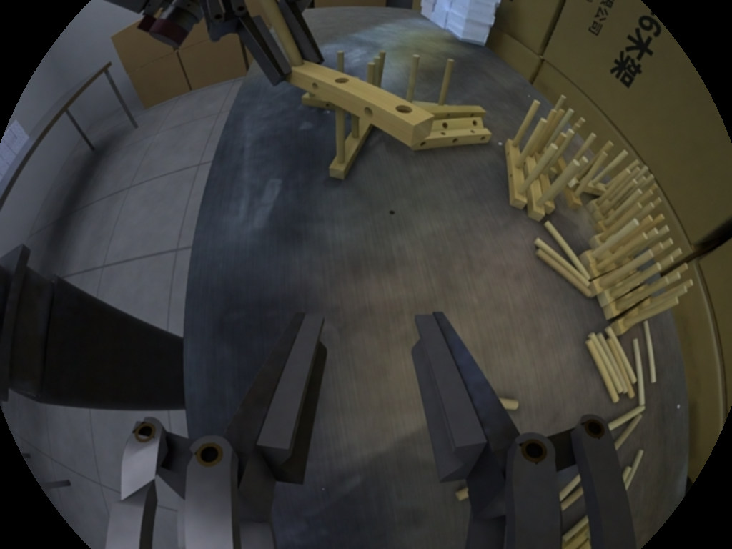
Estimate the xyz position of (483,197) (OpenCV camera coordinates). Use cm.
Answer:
(14.6, -9.5, 30.2)

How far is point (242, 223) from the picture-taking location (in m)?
0.271

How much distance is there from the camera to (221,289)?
0.784 feet

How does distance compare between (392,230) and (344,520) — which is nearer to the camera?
(344,520)

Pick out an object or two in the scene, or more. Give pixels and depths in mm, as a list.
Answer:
- peg rack [615, 306]: 232 mm
- pale wooden holed bar [437, 125]: 326 mm
- loose dowel [561, 271]: 258 mm

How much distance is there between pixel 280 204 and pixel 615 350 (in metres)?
0.439

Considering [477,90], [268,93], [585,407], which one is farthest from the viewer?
[477,90]

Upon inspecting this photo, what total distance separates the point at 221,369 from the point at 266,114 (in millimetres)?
377

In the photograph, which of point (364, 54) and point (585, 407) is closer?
point (585, 407)

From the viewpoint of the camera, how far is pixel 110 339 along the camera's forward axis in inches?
9.99

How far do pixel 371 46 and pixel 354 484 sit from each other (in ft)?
2.706

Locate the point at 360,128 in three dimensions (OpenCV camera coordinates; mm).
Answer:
(-7, -196, 323)

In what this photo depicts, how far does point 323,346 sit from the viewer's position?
0.108 m

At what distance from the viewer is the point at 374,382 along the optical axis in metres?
0.213

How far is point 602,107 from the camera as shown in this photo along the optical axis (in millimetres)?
346

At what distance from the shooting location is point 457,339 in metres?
0.086

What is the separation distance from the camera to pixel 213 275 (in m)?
0.244

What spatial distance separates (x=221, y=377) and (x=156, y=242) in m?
1.317
